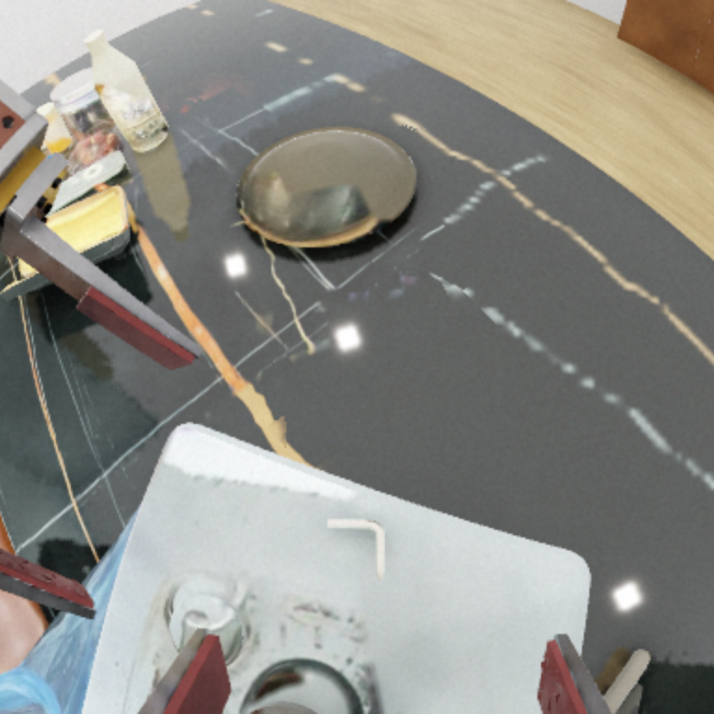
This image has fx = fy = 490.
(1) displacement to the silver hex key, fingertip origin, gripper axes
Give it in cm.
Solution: left: 0.8 cm / up: 1.2 cm / forward: 7.0 cm
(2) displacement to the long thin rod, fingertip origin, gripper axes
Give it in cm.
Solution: right: 16.5 cm / down: 18.1 cm / forward: 14.9 cm
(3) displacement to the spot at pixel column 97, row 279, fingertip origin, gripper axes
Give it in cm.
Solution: left: 8.8 cm / up: 10.3 cm / forward: 3.4 cm
